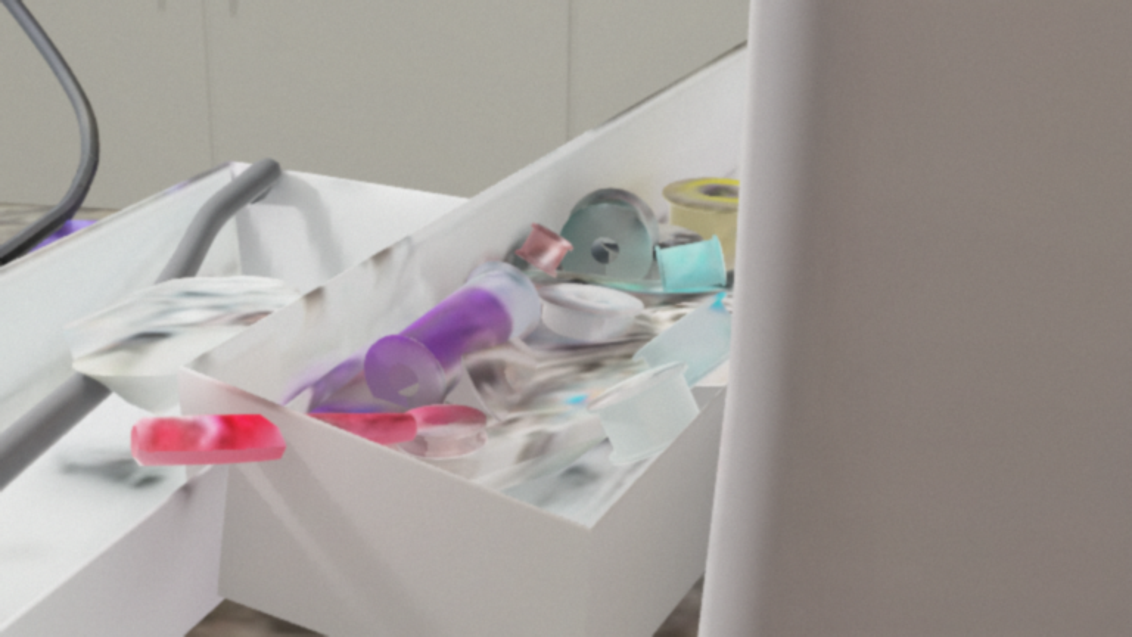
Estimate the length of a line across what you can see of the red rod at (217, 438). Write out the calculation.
Actual size: about 2.1 cm
Opposite edges: (131, 441), (282, 437)
Apparent size = sqrt((282 - 131)^2 + (441 - 437)^2) = 151 px
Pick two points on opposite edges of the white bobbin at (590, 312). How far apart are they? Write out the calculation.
Actual size: about 1.7 cm
Opposite edges: (542, 308), (633, 316)
Apparent size = sqrt((633 - 542)^2 + (316 - 308)^2) = 91 px
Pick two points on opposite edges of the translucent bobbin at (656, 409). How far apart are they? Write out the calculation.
Actual size: about 1.5 cm
Opposite edges: (606, 433), (691, 394)
Apparent size = sqrt((691 - 606)^2 + (433 - 394)^2) = 94 px
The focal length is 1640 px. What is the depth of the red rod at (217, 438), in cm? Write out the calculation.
Depth = focal length * actual size / apparent size = 1640 * 2.1 / 151 = 22.8 cm
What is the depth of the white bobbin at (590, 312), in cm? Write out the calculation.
Depth = focal length * actual size / apparent size = 1640 * 1.7 / 91 = 30.6 cm
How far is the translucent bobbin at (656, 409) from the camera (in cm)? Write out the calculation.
Depth = focal length * actual size / apparent size = 1640 * 1.5 / 94 = 26.2 cm
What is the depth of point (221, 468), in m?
0.243
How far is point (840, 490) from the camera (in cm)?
10.9
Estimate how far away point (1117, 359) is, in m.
0.103
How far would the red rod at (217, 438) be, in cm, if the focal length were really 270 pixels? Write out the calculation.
Depth = focal length * actual size / apparent size = 270 * 2.1 / 151 = 3.8 cm
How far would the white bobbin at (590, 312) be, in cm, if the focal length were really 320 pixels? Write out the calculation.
Depth = focal length * actual size / apparent size = 320 * 1.7 / 91 = 6.0 cm
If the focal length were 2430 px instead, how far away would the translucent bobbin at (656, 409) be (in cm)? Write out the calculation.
Depth = focal length * actual size / apparent size = 2430 * 1.5 / 94 = 38.8 cm
